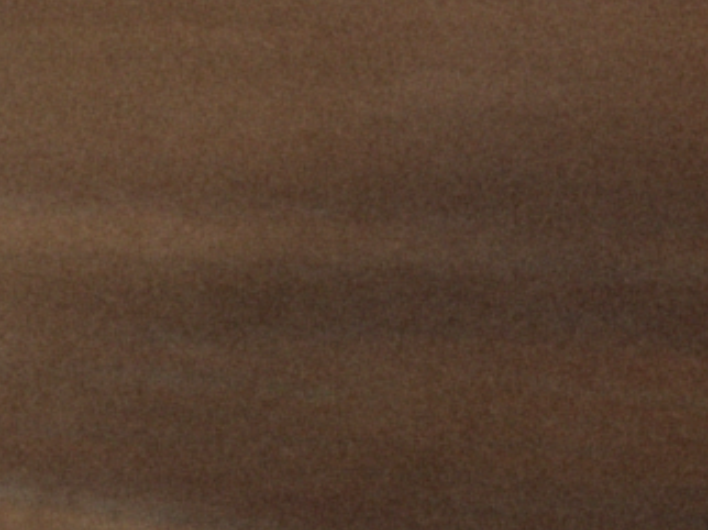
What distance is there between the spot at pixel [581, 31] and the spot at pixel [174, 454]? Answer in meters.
Roughly 0.062 m.
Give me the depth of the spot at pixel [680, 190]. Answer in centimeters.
Roughly 16.7 cm from the viewpoint.
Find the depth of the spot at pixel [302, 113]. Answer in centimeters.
It's roughly 17.3 cm from the lens.
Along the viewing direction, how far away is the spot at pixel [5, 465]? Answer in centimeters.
It's roughly 15.1 cm from the lens.
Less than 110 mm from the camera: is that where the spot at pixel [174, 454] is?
No
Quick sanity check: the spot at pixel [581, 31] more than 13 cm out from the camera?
Yes
